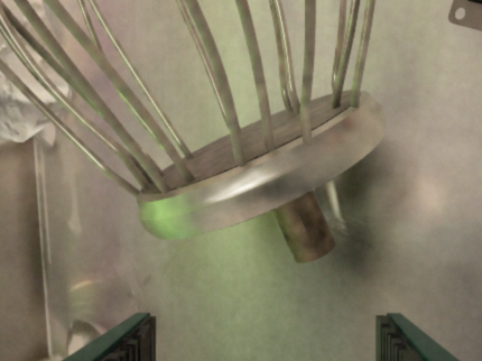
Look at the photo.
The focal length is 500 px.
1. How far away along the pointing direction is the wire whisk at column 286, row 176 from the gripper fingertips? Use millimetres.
41 millimeters
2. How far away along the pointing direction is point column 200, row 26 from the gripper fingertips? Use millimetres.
21 millimeters
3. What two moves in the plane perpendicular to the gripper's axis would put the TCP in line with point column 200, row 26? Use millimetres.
left by 23 millimeters, up by 101 millimeters
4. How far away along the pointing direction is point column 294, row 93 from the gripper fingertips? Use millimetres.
107 millimeters
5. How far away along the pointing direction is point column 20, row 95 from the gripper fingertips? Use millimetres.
319 millimeters
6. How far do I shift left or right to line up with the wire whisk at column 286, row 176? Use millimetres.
right by 5 millimeters
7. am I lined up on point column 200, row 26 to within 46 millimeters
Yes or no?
no
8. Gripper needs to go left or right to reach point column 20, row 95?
left
